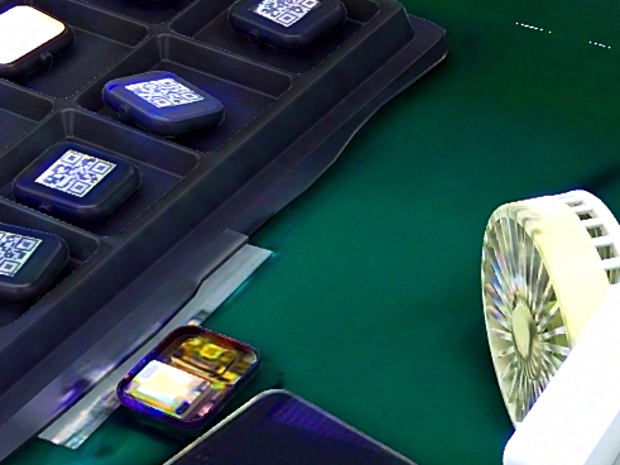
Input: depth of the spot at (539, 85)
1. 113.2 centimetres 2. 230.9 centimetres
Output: 1
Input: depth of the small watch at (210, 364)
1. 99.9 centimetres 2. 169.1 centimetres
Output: 1
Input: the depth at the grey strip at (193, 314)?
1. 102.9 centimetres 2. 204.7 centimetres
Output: 1
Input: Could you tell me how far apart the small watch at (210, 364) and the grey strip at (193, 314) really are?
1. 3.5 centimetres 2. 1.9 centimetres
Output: 1
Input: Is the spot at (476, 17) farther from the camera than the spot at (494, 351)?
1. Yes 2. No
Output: 1
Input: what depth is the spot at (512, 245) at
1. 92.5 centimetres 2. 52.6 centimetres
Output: 1
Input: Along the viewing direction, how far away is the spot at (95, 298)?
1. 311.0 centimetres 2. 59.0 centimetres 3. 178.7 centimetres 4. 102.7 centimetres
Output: 4
